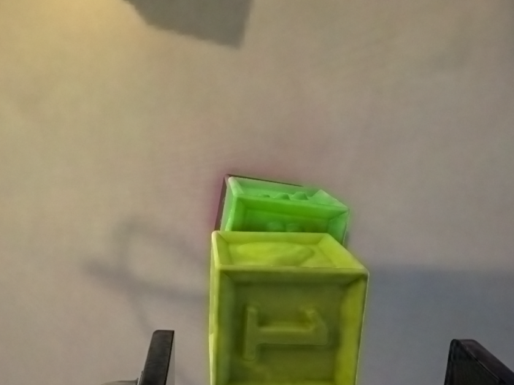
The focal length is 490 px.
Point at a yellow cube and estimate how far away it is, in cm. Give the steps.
Location: (297, 297)
Edge pixels: (209, 315), (363, 319)
Apparent span = sqrt((363 - 209)^2 + (319 - 315)^2) = 154 px
True span: about 5.5 cm
Distance from the camera = focal length * true span / apparent span = 490 * 5.5 / 154 = 17.5 cm
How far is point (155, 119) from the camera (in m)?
0.317
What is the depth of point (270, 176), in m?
0.325
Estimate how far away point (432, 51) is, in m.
0.307
